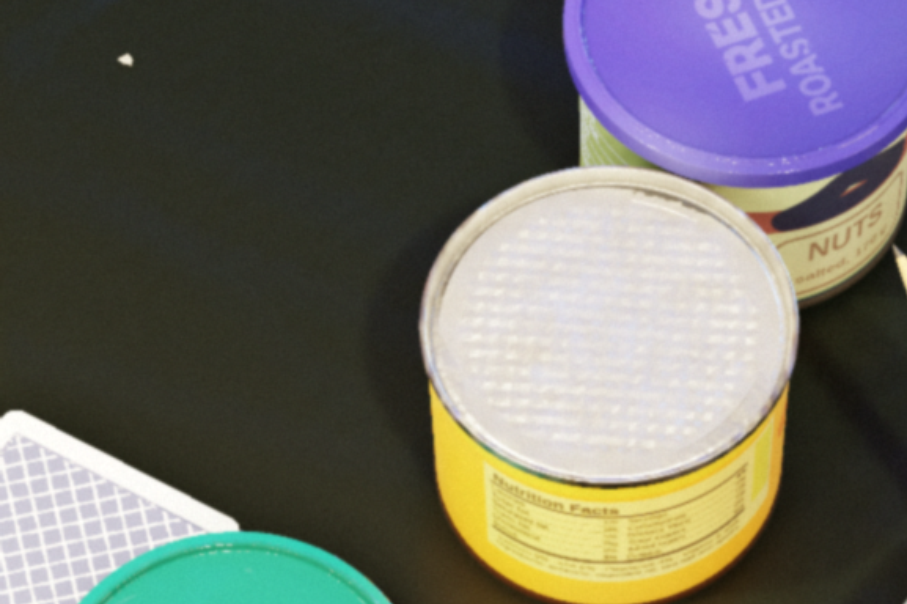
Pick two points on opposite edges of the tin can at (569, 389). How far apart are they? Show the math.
Physical size ≈ 7.8 cm
Endpoints: (430, 389), (787, 389)
Apparent size = 787 - 430 = 357 px
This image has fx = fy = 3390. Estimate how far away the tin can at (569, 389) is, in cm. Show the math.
Depth = focal length × physical size / apparent size = 3390 × 7.8 / 357 = 74.1 cm
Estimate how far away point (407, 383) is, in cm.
81.3
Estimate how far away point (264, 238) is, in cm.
83.4
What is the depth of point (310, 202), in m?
0.841
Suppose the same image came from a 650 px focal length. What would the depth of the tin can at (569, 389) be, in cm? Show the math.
Depth = focal length × physical size / apparent size = 650 × 7.8 / 357 = 14.2 cm
